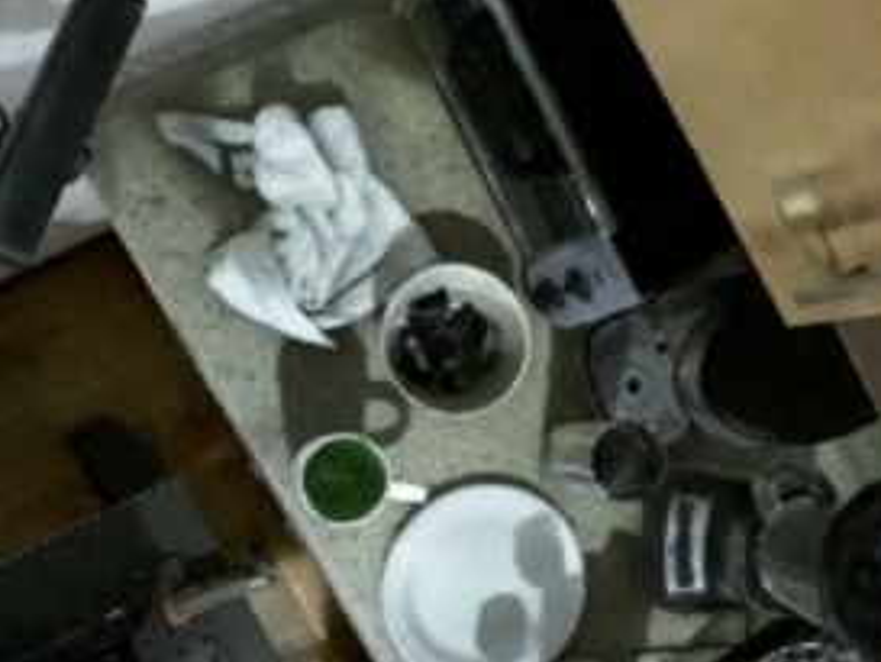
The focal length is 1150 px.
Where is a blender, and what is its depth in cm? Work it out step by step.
Location: (698, 566)
Opposite edges: (697, 465), (700, 613)
Span in pixels = √((700 − 697)² + (613 − 465)²) = 148 px
Physical span ≈ 16.1 cm
Distance from the camera = focal length × physical span ÷ span in pixels = 1150 × 16.1 ÷ 148 = 125.1 cm
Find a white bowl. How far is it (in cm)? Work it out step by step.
Location: (498, 301)
Opposite edges: (455, 264), (455, 416)
Span in pixels = 416 − 264 = 152 px
Physical span ≈ 15.8 cm
Distance from the camera = focal length × physical span ÷ span in pixels = 1150 × 15.8 ÷ 152 = 119.5 cm
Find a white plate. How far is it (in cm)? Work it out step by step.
Location: (466, 602)
Opposite edges: (381, 589), (583, 589)
Span in pixels = 583 − 381 = 202 px
Physical span ≈ 22.1 cm
Distance from the camera = focal length × physical span ÷ span in pixels = 1150 × 22.1 ÷ 202 = 125.8 cm
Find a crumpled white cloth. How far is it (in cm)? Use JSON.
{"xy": [324, 208], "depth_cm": 116.7}
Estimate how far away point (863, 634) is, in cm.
101.5
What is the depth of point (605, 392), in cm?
128.9
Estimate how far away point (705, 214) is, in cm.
112.8
